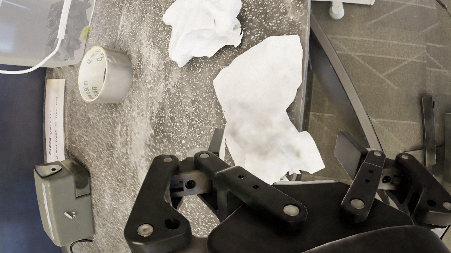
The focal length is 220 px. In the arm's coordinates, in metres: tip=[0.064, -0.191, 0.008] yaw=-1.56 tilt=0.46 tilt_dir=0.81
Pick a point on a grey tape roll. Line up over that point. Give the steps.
Grey tape roll: pixel (97, 92)
Spot straight below the gripper: (281, 134)
Gap right in the picture ≈ -0.294 m
Gap up in the picture ≈ 0.034 m
Picture right, in the arm's axes = (cos(yaw), sin(yaw)) = (cos(-1.56), sin(-1.56)) = (0.011, -1.000)
Picture up, in the arm's axes = (-sin(yaw), cos(yaw)) = (1.000, 0.011)
Move = gap right × picture right + gap up × picture up = -0.294 × (0.011, -1.000) + 0.034 × (1.000, 0.011) = (0.031, 0.294) m
New position = tip + move = (0.064, -0.191) + (0.031, 0.294) = (0.095, 0.103) m
Length of the move = √(0.031² + 0.294²) = 0.296 m
Already lined up (within 0.02 m)? 0.296 ≥ 0.02, so no
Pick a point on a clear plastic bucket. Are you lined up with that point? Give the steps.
Clear plastic bucket: pixel (45, 30)
Spot straight below the gripper: (281, 134)
Gap right in the picture ≈ -0.374 m
Gap up in the picture ≈ 0.136 m
Picture right, in the arm's axes = (cos(yaw), sin(yaw)) = (cos(-1.56), sin(-1.56)) = (0.011, -1.000)
Picture up, in the arm's axes = (-sin(yaw), cos(yaw)) = (1.000, 0.011)
Move = gap right × picture right + gap up × picture up = -0.374 × (0.011, -1.000) + 0.136 × (1.000, 0.011) = (0.132, 0.375) m
New position = tip + move = (0.064, -0.191) + (0.132, 0.375) = (0.196, 0.184) m
Length of the move = √(0.132² + 0.375²) = 0.398 m
Lined up (within 0.02 m)? 0.398 ≥ 0.02, so no
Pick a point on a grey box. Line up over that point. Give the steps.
Grey box: pixel (68, 214)
Spot straight below the gripper: (281, 134)
Gap right in the picture ≈ -0.364 m
Gap up in the picture ≈ -0.190 m
Picture right, in the arm's axes = (cos(yaw), sin(yaw)) = (cos(-1.56), sin(-1.56)) = (0.011, -1.000)
Picture up, in the arm's axes = (-sin(yaw), cos(yaw)) = (1.000, 0.011)
Move = gap right × picture right + gap up × picture up = -0.364 × (0.011, -1.000) + (-0.190) × (1.000, 0.011) = (-0.194, 0.362) m
New position = tip + move = (0.064, -0.191) + (-0.194, 0.362) = (-0.130, 0.171) m
Length of the move = √((-0.194)² + 0.362²) = 0.411 m
Already lined up (within 0.02 m)? 0.411 ≥ 0.02, so no
